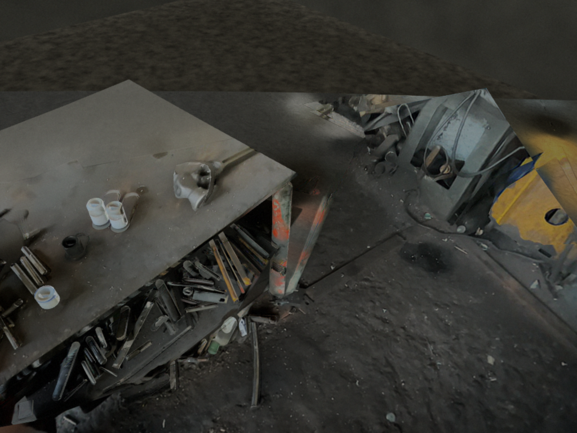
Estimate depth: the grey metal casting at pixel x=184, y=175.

~954mm

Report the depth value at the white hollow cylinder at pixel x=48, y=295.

~747mm

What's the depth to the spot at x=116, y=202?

~851mm

